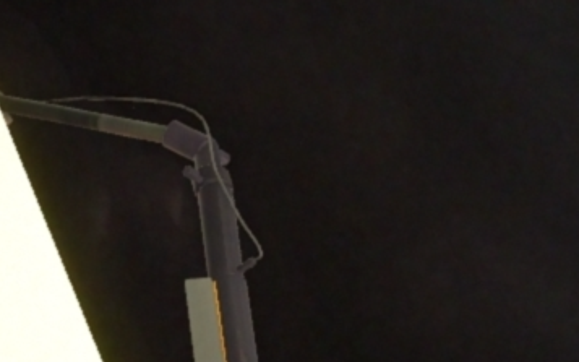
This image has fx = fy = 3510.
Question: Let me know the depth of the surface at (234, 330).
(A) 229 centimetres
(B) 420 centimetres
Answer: B

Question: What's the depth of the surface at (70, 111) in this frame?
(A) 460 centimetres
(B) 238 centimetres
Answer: A

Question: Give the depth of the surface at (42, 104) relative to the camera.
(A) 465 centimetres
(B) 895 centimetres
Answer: A

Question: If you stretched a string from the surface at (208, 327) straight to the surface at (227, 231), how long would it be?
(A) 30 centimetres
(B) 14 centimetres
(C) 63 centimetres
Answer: B

